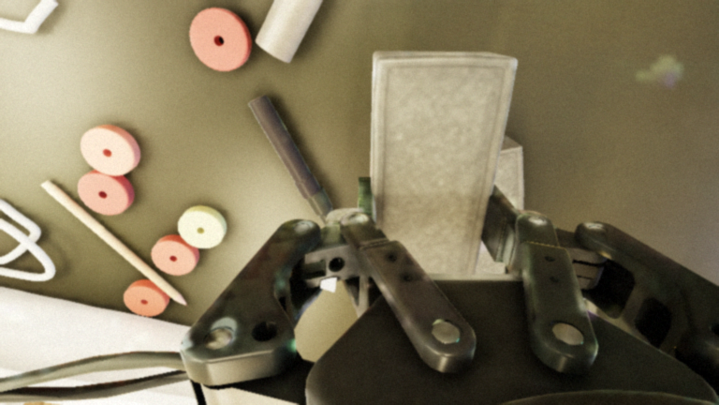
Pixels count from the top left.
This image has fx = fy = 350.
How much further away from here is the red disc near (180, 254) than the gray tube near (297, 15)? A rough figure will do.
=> ~9 cm.
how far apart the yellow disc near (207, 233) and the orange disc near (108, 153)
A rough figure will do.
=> ~9 cm.
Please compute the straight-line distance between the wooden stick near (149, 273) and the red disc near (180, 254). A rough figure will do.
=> ~4 cm.
